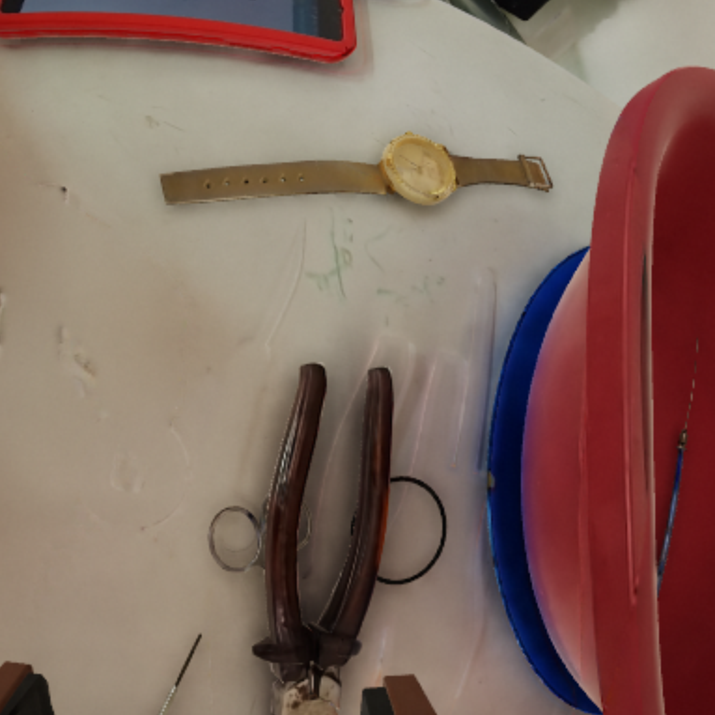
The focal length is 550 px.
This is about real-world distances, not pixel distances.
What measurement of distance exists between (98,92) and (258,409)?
6.45 inches

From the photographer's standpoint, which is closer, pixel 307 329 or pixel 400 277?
pixel 307 329

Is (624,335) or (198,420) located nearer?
(624,335)

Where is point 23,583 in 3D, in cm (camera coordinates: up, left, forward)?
(-8.1, 12.3, 16.4)

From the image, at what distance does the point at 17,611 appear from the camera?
16.0cm

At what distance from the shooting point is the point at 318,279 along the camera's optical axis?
23.5 cm

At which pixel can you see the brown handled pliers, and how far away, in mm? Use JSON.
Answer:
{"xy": [282, 648], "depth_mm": 179}

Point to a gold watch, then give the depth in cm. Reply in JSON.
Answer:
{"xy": [415, 155], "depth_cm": 26.3}

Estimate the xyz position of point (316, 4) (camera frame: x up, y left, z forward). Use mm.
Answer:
(188, 14, 252)

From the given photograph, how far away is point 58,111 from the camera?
205mm

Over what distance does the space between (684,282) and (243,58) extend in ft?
0.949

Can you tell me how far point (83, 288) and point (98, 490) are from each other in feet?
0.259

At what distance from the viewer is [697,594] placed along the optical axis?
300 millimetres

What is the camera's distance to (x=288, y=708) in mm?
178

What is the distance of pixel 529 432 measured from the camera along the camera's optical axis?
21.8 centimetres

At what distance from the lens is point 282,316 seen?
22.6 cm

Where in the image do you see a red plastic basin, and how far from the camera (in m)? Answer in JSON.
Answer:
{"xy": [708, 702], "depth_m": 0.235}

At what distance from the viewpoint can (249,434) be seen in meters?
0.210

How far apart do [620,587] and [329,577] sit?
0.130 m

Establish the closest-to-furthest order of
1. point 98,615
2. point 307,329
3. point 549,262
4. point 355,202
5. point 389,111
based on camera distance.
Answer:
point 98,615
point 307,329
point 355,202
point 389,111
point 549,262
